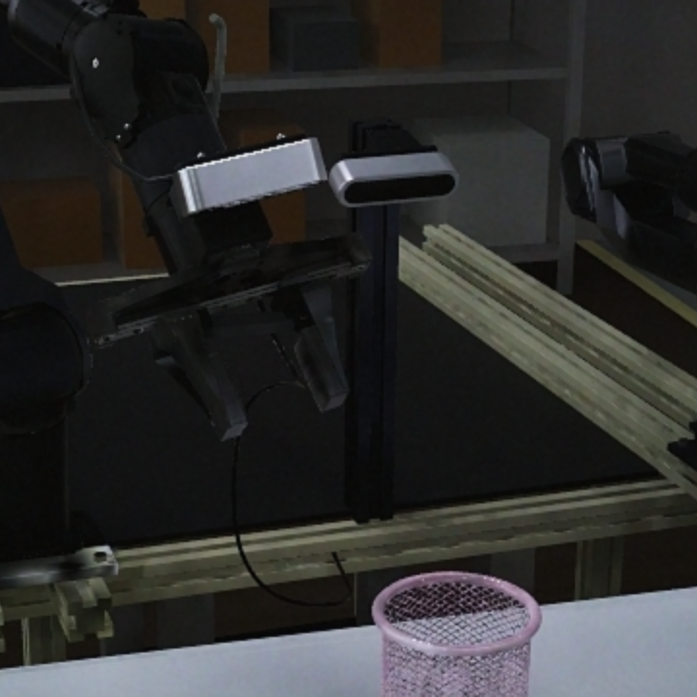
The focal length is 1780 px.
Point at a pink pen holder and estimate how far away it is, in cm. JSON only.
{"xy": [419, 647], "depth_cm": 89.2}
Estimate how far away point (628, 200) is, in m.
1.540
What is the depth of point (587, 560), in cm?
158.1
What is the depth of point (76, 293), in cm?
191.3
